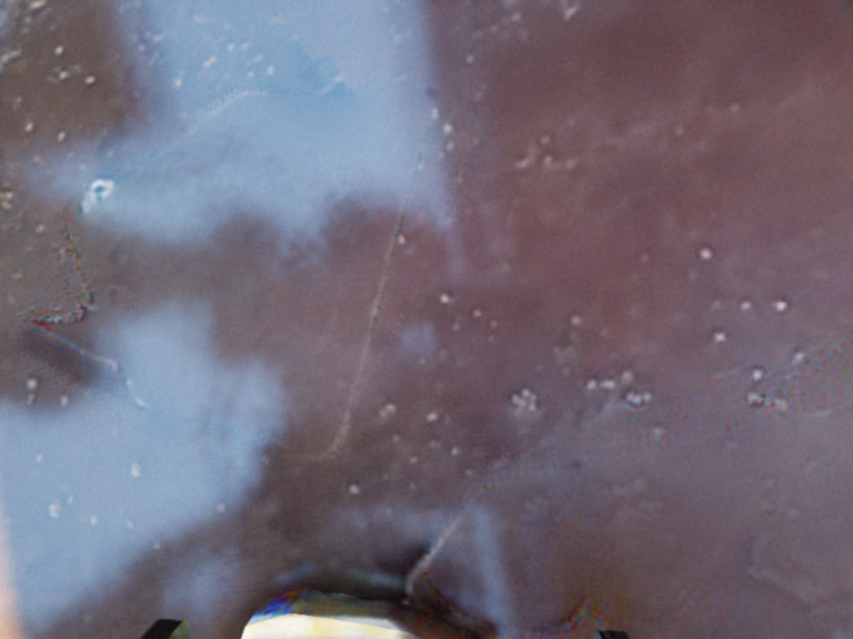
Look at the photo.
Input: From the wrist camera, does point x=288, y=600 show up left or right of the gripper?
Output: The answer is left.
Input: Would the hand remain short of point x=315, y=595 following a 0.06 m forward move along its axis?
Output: no
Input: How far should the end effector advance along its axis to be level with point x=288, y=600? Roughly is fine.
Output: About 0.03 m, forward only.
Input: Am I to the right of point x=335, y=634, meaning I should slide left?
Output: yes
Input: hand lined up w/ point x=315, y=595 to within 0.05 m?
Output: yes
